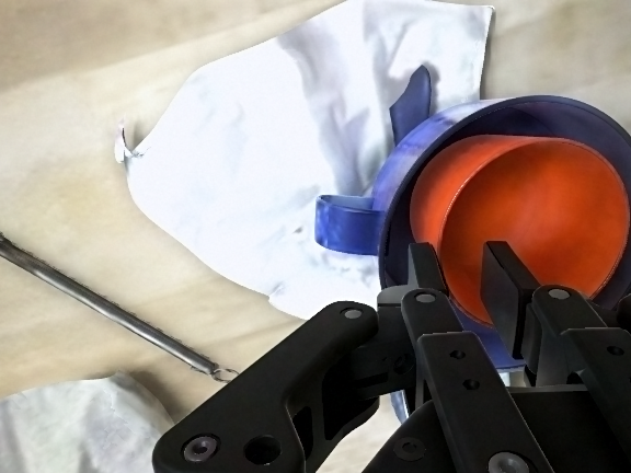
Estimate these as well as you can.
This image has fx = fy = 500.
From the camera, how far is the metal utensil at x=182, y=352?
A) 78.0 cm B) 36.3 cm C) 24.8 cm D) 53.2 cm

C

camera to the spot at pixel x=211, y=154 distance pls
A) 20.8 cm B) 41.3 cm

A

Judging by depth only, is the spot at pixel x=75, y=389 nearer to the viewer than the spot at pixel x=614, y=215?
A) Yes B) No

B

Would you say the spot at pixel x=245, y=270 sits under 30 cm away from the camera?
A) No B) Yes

B

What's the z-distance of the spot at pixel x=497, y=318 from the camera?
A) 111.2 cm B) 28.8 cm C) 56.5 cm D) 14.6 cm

D

